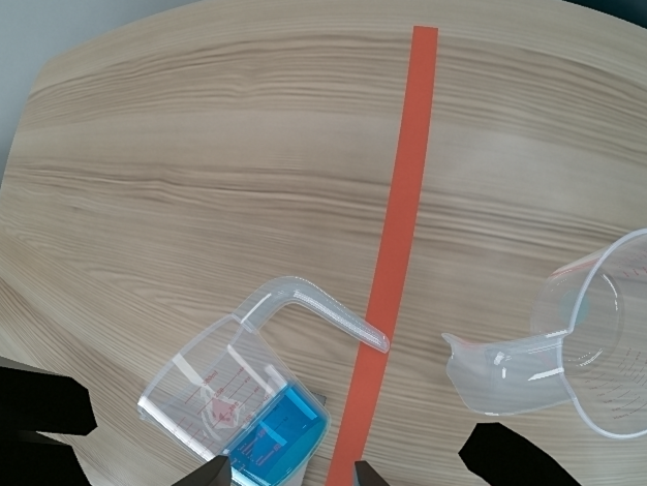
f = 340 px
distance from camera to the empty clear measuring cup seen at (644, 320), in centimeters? Approx. 13.2 cm
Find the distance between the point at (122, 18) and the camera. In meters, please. Approx. 0.581 m
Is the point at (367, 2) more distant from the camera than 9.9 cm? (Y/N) Y
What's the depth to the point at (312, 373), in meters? Approx. 0.217 m
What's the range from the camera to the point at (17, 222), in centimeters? Approx. 36.2 cm
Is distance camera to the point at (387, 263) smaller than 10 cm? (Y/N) N
